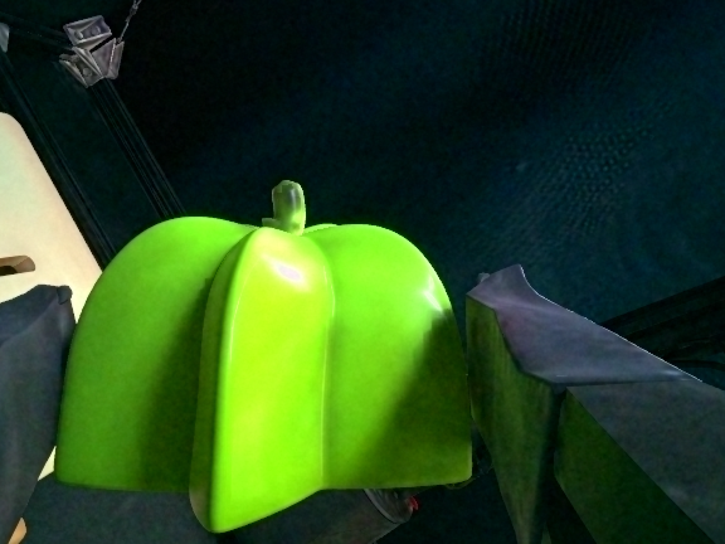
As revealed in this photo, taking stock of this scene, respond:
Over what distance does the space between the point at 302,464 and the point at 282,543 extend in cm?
50.2

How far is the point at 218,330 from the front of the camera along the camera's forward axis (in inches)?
2.98

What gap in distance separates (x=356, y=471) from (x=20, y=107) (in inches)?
21.80

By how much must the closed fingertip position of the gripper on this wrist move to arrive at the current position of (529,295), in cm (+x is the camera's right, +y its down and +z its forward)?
(3.0, -0.2, -0.9)

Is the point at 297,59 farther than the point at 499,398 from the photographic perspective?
Yes

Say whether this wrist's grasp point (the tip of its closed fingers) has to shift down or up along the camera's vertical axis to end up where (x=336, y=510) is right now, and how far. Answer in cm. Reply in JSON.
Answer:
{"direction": "down", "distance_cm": 16.3}

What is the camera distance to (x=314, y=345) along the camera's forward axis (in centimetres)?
8.4

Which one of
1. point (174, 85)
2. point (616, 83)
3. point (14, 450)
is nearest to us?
point (14, 450)

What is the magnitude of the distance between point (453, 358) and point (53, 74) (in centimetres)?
68.3

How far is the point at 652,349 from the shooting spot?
49.9 centimetres

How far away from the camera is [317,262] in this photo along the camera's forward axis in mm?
88

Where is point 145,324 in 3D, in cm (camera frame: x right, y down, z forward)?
(-2.4, 0.6, 8.6)

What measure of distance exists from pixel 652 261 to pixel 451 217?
21.1cm

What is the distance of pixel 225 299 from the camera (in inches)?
3.02

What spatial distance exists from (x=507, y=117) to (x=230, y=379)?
26.46 inches

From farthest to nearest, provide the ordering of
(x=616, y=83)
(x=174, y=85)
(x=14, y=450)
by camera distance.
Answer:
(x=174, y=85) > (x=616, y=83) > (x=14, y=450)

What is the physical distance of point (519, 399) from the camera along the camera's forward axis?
0.232ft

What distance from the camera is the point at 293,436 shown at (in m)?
0.081

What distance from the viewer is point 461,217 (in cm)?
74.8

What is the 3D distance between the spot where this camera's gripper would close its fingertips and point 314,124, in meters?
0.648

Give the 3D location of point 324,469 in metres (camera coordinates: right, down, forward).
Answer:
(-0.004, 0.022, 0.086)

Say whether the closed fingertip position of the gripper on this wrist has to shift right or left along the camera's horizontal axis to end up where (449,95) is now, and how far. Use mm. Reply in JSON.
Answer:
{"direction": "right", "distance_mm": 90}

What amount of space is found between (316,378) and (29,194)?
11.34 inches

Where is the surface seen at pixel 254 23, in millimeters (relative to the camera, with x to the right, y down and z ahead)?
(-100, -230, 717)

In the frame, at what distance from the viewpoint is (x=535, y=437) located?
6.8 centimetres

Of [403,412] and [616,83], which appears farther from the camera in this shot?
[616,83]
